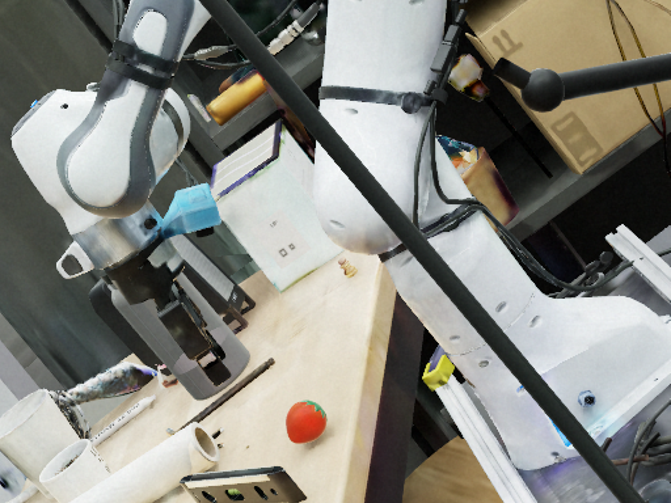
The span of the small red toy from edge to edge is 0.04 meters.
By my estimate, the small red toy is 2.77 meters from the camera.
